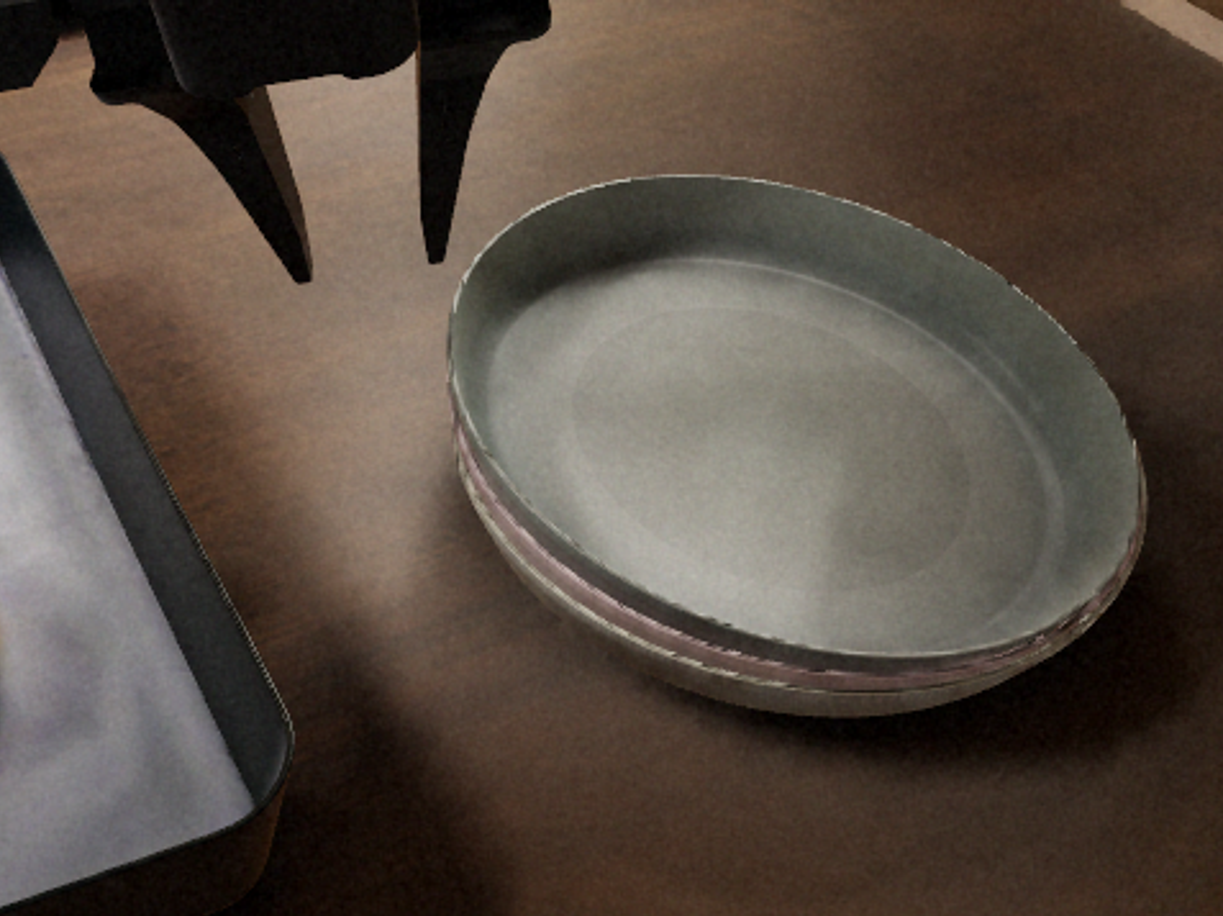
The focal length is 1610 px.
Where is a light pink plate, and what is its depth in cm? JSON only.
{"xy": [567, 578], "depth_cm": 38.1}
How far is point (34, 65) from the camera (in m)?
0.347
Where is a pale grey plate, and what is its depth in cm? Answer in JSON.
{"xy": [737, 339], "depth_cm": 46.5}
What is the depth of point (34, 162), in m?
0.548
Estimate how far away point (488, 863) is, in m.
0.365
